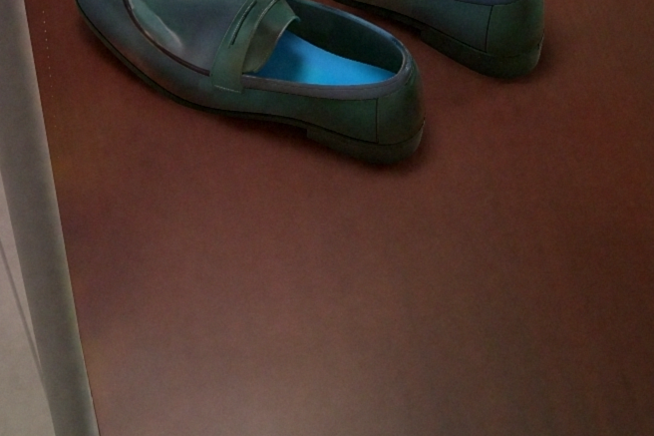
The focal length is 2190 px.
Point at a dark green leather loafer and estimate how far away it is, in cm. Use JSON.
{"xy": [380, 91], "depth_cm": 170.0}
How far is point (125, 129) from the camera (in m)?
1.81
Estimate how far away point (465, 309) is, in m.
1.71
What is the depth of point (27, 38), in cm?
84.8
